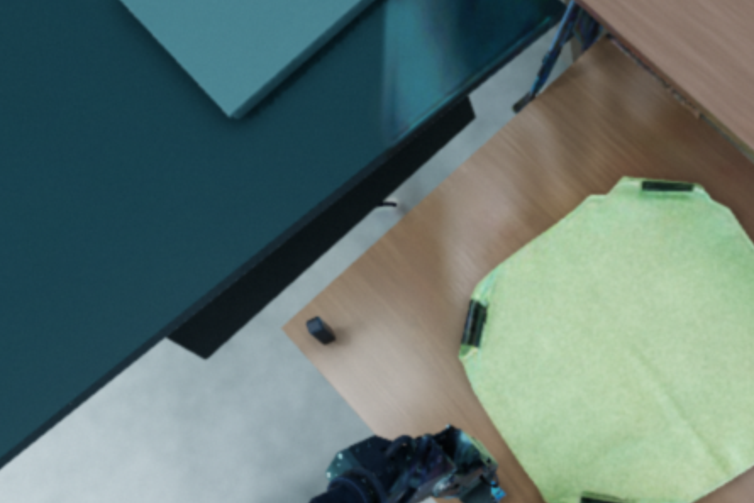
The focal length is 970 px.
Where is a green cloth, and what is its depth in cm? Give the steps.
Pixel: (659, 402)
Edge pixels: (559, 220), (730, 479)
Apparent size = √((730 − 559)² + (479 − 220)²) = 310 px
Actual size ≈ 30.4 cm
Depth = focal length × actual size ÷ apparent size = 970 × 30.4 ÷ 310 = 95.1 cm
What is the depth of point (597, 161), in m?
1.01
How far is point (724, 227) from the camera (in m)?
0.96
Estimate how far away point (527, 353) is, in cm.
96.1
